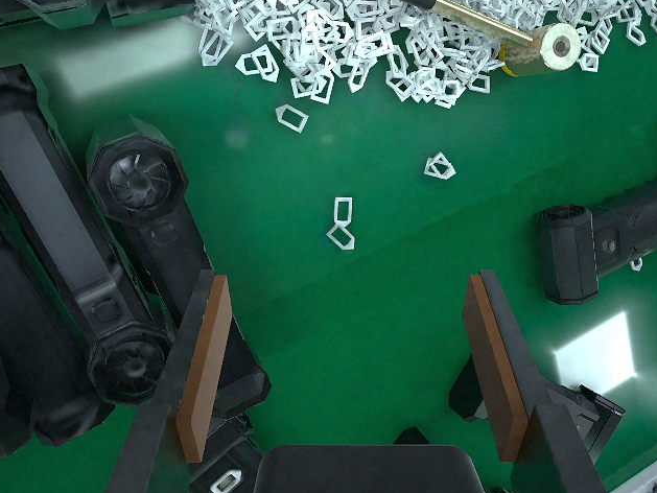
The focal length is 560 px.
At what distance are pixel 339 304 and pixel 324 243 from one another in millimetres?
56

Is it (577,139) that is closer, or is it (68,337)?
(68,337)

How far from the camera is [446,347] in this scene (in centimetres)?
42.7

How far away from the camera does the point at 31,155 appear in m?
0.230

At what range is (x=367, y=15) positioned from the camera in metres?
0.312

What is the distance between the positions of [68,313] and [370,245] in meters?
0.181

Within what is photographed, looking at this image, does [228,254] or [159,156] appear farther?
[228,254]

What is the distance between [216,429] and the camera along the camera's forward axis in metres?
0.331

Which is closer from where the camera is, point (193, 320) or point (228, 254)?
point (193, 320)

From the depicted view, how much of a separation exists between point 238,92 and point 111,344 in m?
0.149

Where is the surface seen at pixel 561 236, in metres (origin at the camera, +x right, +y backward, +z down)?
(0.168, -0.399, -0.007)

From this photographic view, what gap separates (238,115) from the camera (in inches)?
12.30

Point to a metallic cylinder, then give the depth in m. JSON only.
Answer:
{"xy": [519, 53], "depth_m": 0.337}

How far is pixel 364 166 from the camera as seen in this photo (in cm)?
34.7

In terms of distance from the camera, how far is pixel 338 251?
1.164 feet

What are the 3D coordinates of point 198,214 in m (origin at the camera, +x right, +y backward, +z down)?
(-0.074, -0.318, -0.018)

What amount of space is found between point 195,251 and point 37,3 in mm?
119

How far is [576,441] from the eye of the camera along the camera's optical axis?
0.100m
